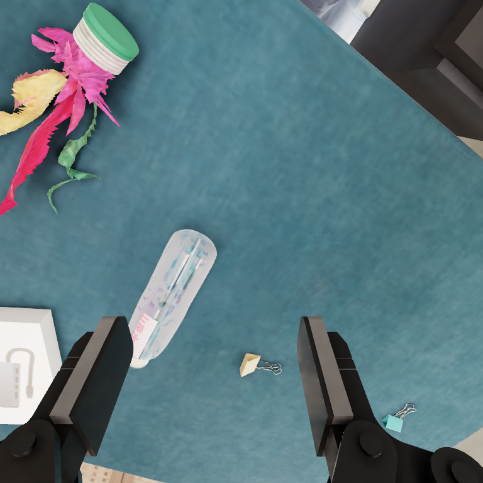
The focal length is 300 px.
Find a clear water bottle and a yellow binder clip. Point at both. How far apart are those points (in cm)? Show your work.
Clear water bottle: pixel (184, 277), depth ≈ 29.7 cm
Yellow binder clip: pixel (251, 360), depth ≈ 42.6 cm
Difference across the image ≈ 14.9 cm
Depth difference = 42.6 − 29.7 = 12.9 cm
Straight-line distance = √(difference across the image² + depth difference²) = √(14.9² + 12.9²) = 19.7 cm
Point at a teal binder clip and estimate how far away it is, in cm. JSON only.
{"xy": [394, 423], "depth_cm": 49.8}
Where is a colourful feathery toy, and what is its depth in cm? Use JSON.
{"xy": [90, 38], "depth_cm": 21.6}
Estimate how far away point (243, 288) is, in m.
0.372
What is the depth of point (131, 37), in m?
0.243
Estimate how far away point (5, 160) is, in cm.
29.2
